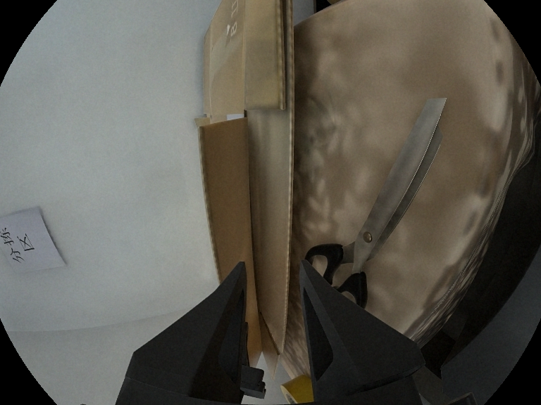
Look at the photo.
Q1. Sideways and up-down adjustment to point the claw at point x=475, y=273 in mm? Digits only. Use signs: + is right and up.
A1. (298, -90)

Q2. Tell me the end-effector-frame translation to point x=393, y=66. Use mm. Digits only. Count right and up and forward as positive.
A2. (56, 107, 9)

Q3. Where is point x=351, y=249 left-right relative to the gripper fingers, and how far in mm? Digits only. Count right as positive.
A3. 52

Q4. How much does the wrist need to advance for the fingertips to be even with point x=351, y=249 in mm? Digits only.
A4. 15

